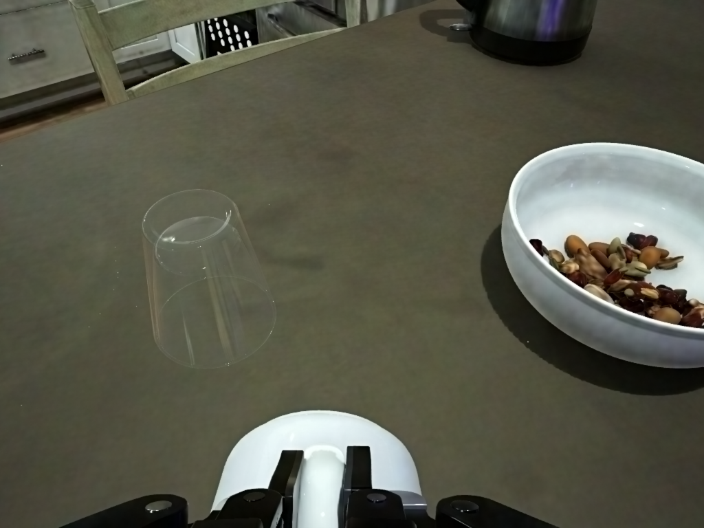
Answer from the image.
Say the depth of the clear cup at (215, 274).
a. 27.1 cm
b. 57.1 cm
Answer: a
From the camera, how far is point (94, 416)?
a. 13.0 cm
b. 28.4 cm
c. 136.9 cm
d. 62.4 cm
Answer: b
does point (582, 188) sit further than 20 cm away from the lens
a. No
b. Yes
Answer: b
the depth at point (136, 351)?
a. 31.5 cm
b. 17.1 cm
Answer: a
Checking: how far is point (353, 425) from my camera right now?
a. 4.7 cm
b. 19.5 cm
c. 7.5 cm
d. 12.1 cm
Answer: b
Tell me the distance between the camera and point (492, 32).
a. 273.8 cm
b. 127.8 cm
c. 59.7 cm
d. 586.4 cm
Answer: c
What's the camera depth reading for point (583, 445)?
a. 28.0 cm
b. 61.5 cm
c. 135.3 cm
Answer: a
